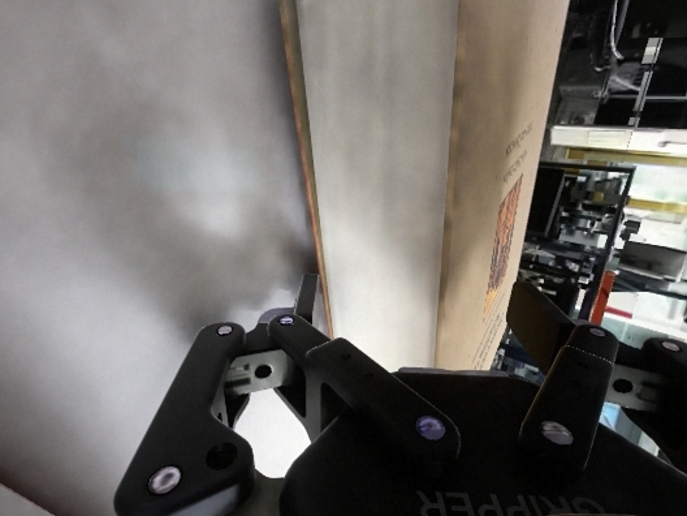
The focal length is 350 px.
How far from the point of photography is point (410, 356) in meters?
0.142

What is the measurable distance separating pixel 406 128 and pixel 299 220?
6.2cm

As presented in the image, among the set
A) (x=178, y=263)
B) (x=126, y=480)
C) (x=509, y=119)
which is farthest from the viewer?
(x=509, y=119)

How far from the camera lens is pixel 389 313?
0.459ft

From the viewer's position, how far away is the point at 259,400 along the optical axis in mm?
154

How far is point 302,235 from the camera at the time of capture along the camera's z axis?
149mm

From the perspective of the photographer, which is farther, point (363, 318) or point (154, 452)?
point (363, 318)

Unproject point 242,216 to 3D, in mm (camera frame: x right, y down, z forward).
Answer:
(-35, -14, 122)

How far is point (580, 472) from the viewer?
6.7cm

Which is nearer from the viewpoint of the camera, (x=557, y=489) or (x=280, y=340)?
(x=557, y=489)

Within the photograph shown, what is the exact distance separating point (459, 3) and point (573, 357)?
90 mm

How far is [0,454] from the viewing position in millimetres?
84

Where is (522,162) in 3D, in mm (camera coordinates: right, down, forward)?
(95, -51, 184)

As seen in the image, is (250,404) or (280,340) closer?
(280,340)

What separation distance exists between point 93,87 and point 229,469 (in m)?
0.088

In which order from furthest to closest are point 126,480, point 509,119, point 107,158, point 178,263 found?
point 509,119 > point 178,263 > point 107,158 > point 126,480

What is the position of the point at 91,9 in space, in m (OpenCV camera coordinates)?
(-0.055, -0.054, 0.076)

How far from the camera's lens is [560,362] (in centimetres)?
9.0

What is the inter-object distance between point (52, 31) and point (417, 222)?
0.327ft

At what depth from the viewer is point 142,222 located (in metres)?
0.096

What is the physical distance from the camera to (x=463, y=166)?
0.097 meters

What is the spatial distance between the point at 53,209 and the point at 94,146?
0.017m

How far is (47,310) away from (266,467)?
127mm
